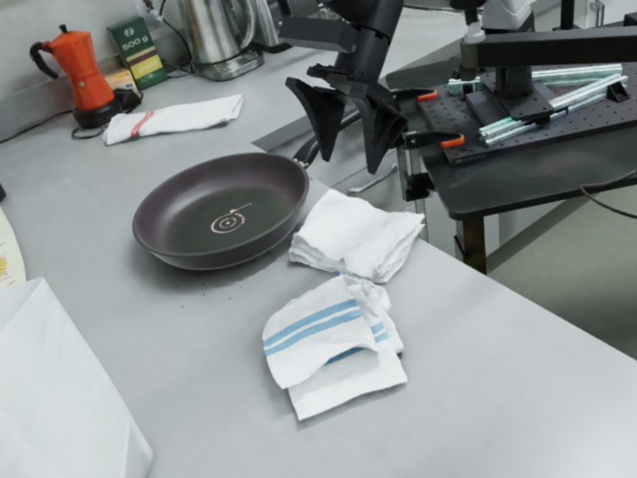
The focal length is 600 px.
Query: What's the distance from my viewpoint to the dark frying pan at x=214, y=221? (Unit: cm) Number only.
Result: 107.6
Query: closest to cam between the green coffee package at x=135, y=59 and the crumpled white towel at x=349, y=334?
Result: crumpled white towel
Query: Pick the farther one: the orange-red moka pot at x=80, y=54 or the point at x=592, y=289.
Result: point at x=592, y=289
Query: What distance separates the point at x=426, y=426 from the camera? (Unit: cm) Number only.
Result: 65.9
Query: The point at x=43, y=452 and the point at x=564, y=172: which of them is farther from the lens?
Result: point at x=564, y=172
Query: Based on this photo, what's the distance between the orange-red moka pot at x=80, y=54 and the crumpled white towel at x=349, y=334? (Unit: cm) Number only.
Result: 112.2
